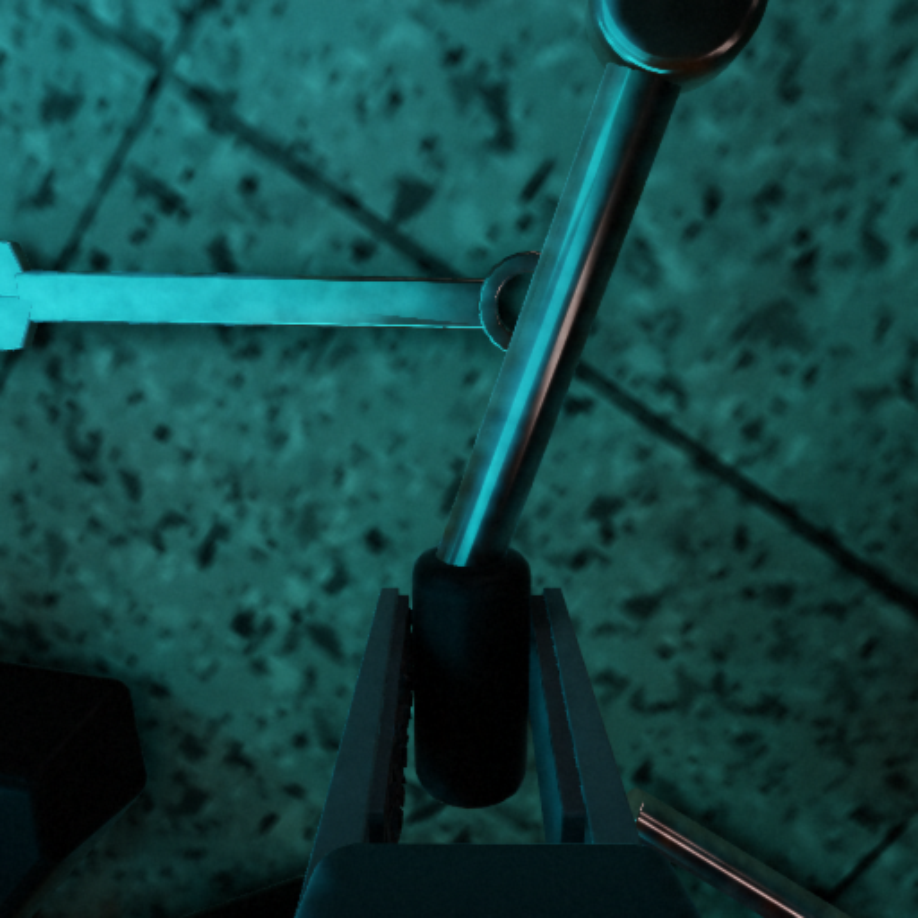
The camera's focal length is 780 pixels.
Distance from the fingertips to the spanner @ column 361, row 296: 98 mm.
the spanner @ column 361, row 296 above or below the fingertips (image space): Above.
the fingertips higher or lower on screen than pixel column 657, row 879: Higher.
